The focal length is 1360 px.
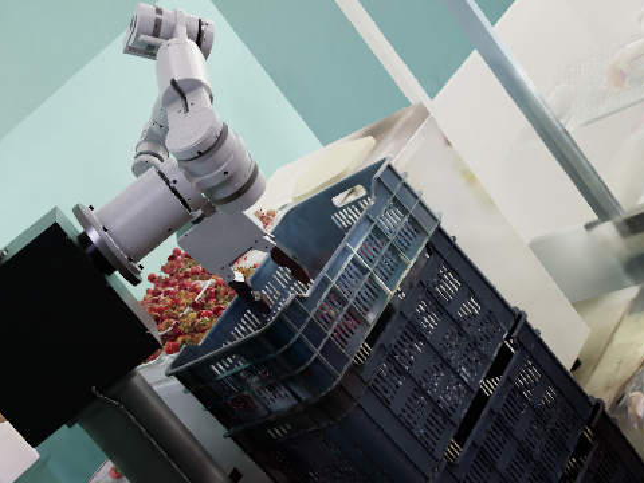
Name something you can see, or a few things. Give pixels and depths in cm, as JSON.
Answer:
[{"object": "dark blue plastic crate", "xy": [281, 352], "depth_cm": 260.7}, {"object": "strawberries", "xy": [189, 291], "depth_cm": 333.2}]

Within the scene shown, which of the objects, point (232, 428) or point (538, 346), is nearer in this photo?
point (232, 428)

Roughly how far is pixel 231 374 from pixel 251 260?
31.50 inches

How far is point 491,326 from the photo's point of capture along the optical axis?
2996mm

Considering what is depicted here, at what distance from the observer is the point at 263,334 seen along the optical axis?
2613 mm

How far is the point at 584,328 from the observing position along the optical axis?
3930 mm

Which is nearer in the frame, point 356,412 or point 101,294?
point 101,294

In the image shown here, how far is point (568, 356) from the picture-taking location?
3.850 meters

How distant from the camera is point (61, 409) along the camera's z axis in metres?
2.311

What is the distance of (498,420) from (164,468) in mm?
831

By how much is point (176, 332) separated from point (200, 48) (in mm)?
860

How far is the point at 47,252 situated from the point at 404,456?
87.0 cm

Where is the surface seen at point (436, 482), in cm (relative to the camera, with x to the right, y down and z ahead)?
(22.9, 48.0, 271.6)

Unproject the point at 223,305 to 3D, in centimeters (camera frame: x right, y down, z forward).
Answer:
(-23.0, 14.9, 317.2)

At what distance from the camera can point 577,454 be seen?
328.6 cm

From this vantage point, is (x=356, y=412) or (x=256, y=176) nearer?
(x=256, y=176)

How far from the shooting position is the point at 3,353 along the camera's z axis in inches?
89.55

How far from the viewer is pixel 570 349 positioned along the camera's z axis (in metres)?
3.866
